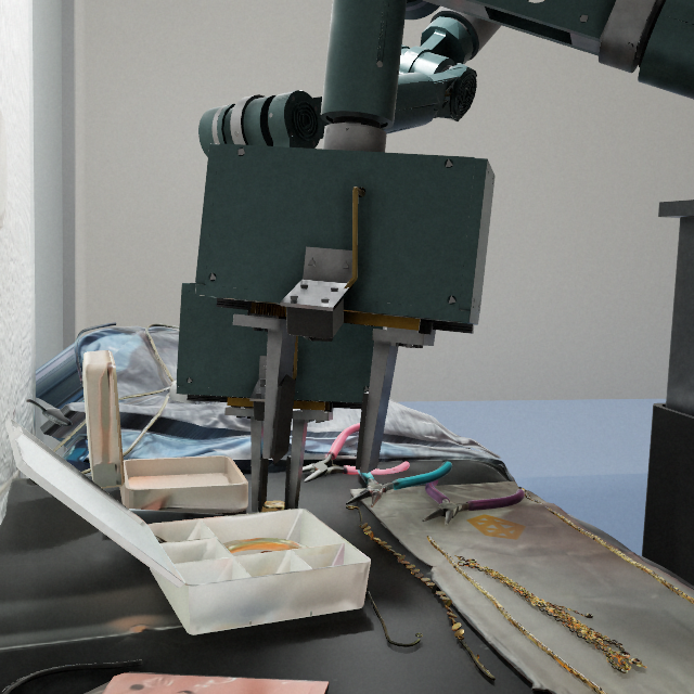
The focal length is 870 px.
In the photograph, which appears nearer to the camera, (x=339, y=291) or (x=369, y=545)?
(x=339, y=291)

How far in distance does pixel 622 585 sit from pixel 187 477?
380 millimetres

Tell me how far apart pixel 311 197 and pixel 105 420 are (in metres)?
0.29

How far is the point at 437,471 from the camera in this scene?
77.4 centimetres

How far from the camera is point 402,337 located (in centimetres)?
44.5

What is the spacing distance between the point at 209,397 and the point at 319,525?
143 millimetres

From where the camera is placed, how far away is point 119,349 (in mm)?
1030

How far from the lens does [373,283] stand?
44.6 centimetres

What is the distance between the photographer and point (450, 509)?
2.277 ft

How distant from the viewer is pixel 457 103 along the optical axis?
931 millimetres

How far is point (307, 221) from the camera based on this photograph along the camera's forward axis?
1.495ft

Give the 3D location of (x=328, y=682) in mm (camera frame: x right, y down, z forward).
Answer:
(-9, 163, 422)

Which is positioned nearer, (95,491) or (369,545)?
(95,491)

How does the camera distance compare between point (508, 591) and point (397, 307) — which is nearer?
point (397, 307)

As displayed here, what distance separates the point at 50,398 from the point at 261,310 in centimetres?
68.0

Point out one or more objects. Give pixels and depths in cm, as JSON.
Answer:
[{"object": "cream jewellery case", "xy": [165, 480], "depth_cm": 75.2}, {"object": "white compartment box", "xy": [205, 604], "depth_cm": 47.5}, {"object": "purple handled pliers", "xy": [499, 502], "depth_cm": 72.0}, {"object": "gold disc link chain", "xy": [484, 671], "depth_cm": 44.4}]

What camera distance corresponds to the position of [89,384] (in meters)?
0.65

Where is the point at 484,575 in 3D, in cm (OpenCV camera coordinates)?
(9.1, 15.1, 57.4)
